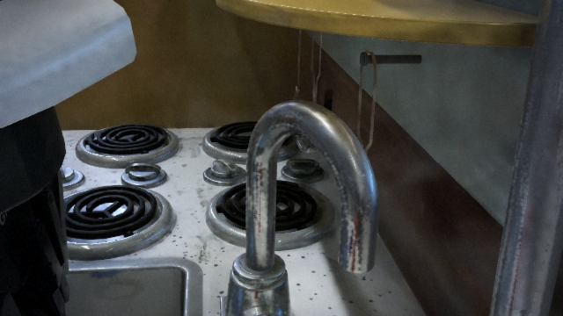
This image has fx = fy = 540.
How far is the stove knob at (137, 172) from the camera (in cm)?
63.0
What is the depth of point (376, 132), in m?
0.540
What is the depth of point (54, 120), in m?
0.225
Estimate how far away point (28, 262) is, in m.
0.253
